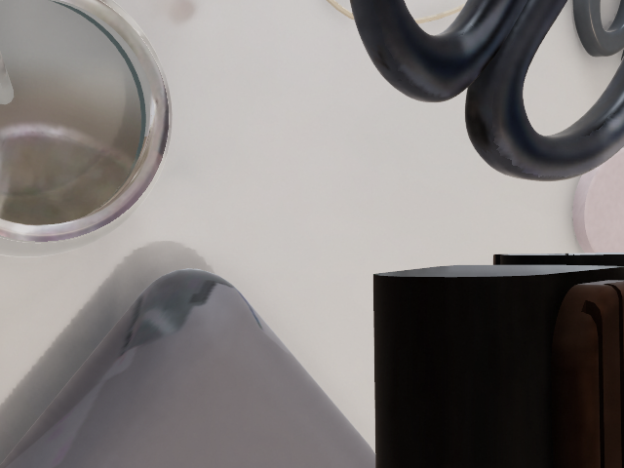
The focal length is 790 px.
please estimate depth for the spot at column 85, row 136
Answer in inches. Approx. 9.3 in
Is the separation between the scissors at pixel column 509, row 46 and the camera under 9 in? Yes
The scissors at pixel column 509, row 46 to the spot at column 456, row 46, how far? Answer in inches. Approx. 0.3 in
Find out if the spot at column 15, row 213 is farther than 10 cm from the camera Yes
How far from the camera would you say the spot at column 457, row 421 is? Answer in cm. Approx. 4.5 cm
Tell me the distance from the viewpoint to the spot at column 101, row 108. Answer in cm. Approx. 23.6 cm
